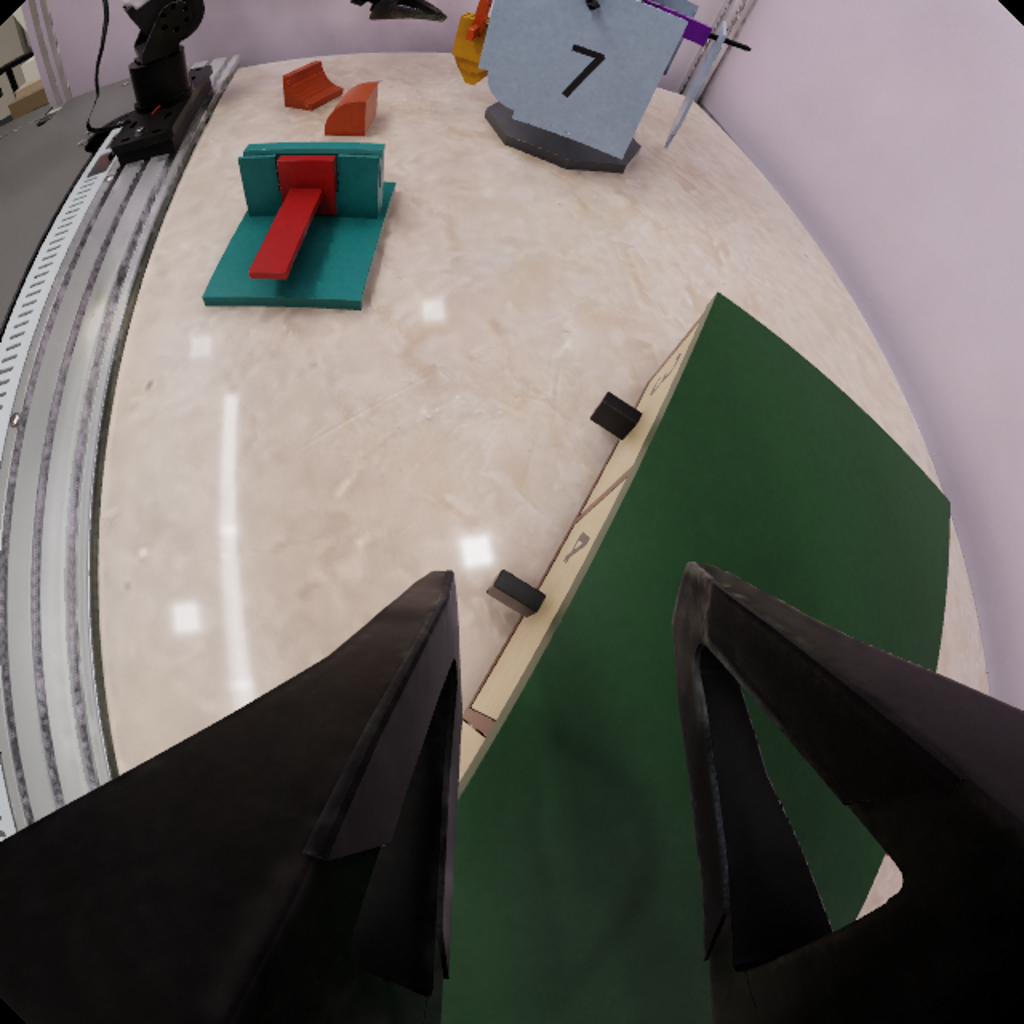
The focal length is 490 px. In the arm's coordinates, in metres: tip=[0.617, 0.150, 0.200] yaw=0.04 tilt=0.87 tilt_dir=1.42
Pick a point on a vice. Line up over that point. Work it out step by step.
Vice: pixel (288, 191)
Going straight down, the gripper lands at: (461, 650)
Gap right in the image ≈ -0.140 m
Gap up in the image ≈ 0.282 m
Image right, in the arm's axes = (cos(yaw), sin(yaw)) = (cos(0.04), sin(0.04)) = (0.999, 0.040)
Image up, in the arm's axes = (-sin(yaw), cos(yaw)) = (-0.040, 0.999)
Move = gap right · image right + gap up · image up = -0.140 · (0.999, 0.040) + 0.282 · (-0.040, 0.999) = (-0.151, 0.276) m
Goal = tip + move = (0.617, 0.150) + (-0.151, 0.276) = (0.466, 0.426) m
Length of the move = √((-0.151)² + 0.276²) = 0.315 m
Lined up already (within 0.02 m)? 0.315 ≥ 0.02, so no
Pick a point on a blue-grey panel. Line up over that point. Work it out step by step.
Blue-grey panel: pixel (594, 96)
Going straight down, the gripper lands at: (461, 650)
Gap right in the image ≈ 0.072 m
Gap up in the image ≈ 0.395 m
Image right, in the arm's axes = (cos(yaw), sin(yaw)) = (cos(0.04), sin(0.04)) = (0.999, 0.040)
Image up, in the arm's axes = (-sin(yaw), cos(yaw)) = (-0.040, 0.999)
Move = gap right · image right + gap up · image up = 0.072 · (0.999, 0.040) + 0.395 · (-0.040, 0.999) = (0.056, 0.397) m
Goal = tip + move = (0.617, 0.150) + (0.056, 0.397) = (0.673, 0.547) m
Length of the move = √(0.056² + 0.397²) = 0.401 m
Lined up already (within 0.02 m)? 0.401 ≥ 0.02, so no
